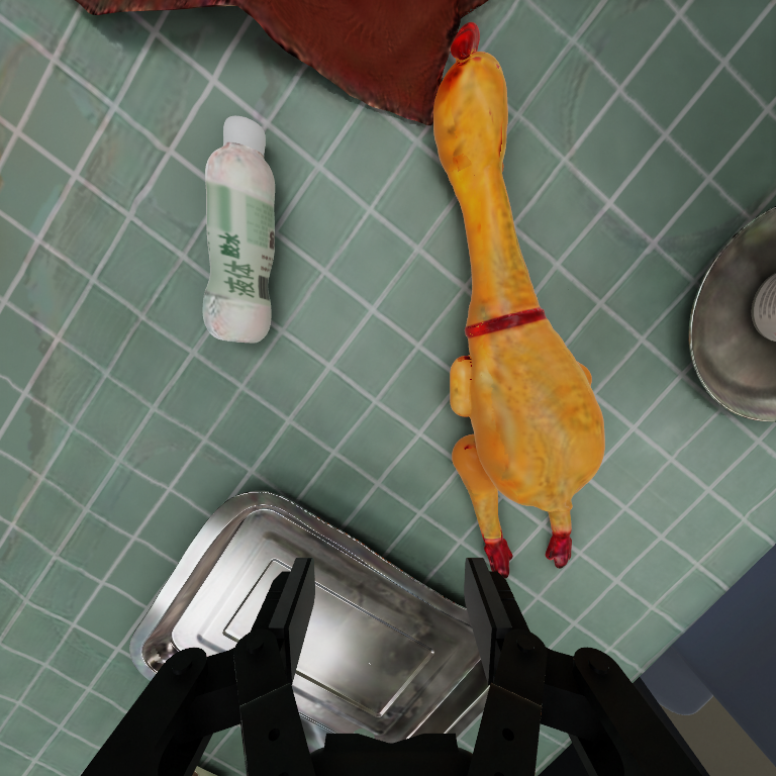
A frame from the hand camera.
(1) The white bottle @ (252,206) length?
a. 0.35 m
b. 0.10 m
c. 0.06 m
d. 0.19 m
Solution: b
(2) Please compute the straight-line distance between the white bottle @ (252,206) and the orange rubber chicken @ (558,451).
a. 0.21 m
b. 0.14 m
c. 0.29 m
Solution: a
